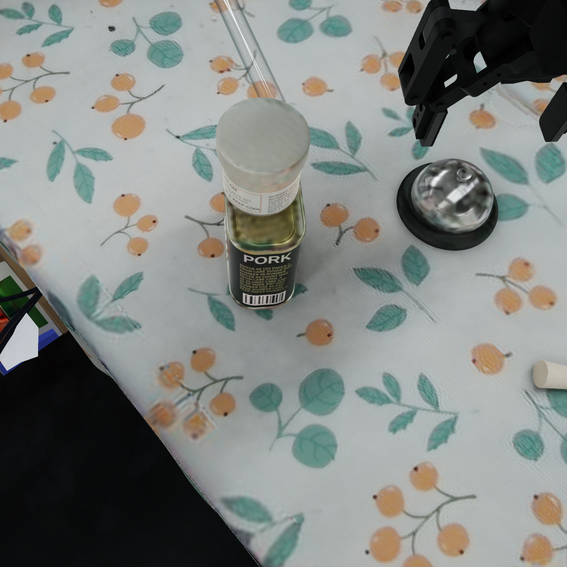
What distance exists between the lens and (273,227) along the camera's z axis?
1.267 ft

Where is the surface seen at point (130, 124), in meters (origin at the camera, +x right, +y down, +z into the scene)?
(-0.133, -0.138, 0.525)

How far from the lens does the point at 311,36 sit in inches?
22.90

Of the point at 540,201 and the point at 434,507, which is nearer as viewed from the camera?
the point at 434,507

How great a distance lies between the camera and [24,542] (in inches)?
34.55

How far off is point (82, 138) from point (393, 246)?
27.7 cm

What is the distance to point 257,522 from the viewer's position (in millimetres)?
396

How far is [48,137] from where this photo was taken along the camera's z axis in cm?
51.4

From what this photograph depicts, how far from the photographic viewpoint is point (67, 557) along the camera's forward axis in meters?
0.873

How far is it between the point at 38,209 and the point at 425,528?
374 millimetres

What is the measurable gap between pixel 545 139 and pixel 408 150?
130 millimetres

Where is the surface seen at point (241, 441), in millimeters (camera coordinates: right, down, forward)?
(-29, 109, 417)

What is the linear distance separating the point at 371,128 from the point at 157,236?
213 millimetres

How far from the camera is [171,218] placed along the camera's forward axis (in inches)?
19.21

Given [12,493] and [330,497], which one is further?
[12,493]

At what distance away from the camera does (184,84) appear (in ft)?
1.799

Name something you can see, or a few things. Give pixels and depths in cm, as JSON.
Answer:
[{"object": "glass tube", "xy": [245, 52], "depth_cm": 54.5}, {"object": "beige cork", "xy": [550, 370], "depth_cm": 43.2}]

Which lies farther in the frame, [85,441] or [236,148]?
[85,441]
